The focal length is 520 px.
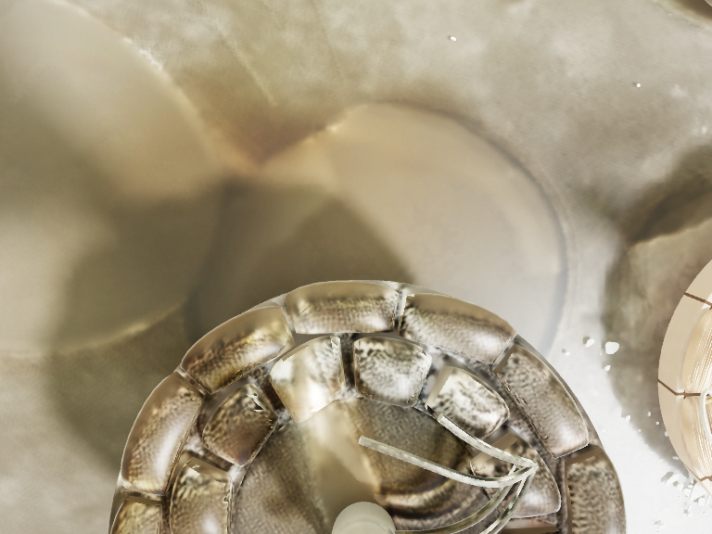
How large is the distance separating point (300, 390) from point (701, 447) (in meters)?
0.157

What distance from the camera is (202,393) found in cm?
15.4

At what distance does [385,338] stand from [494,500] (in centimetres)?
5.0

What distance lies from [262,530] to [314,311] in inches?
2.47

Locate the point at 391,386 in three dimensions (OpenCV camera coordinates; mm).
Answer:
(10, 33, 144)

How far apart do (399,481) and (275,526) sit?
3.7 centimetres

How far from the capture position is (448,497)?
0.481 feet

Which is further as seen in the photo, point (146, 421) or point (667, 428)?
point (667, 428)

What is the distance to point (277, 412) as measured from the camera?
15.3 cm

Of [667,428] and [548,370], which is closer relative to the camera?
[548,370]

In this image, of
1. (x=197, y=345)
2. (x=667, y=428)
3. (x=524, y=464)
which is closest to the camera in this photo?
(x=524, y=464)

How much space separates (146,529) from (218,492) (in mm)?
22

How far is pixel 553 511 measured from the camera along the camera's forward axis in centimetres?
14.3

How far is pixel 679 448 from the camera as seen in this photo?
210 mm

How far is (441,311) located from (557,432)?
0.149 feet

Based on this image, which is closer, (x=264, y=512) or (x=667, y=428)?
(x=264, y=512)

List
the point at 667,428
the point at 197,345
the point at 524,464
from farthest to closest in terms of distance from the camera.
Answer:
the point at 667,428 > the point at 197,345 > the point at 524,464

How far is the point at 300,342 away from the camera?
0.513 feet

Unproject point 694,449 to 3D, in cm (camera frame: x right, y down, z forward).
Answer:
(12.8, 6.9, 19.7)

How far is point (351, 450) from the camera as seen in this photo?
0.150 meters

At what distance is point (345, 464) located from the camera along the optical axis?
0.489 feet

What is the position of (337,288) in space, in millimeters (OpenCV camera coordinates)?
(-5, 6, 153)

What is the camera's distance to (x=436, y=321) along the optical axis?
149mm
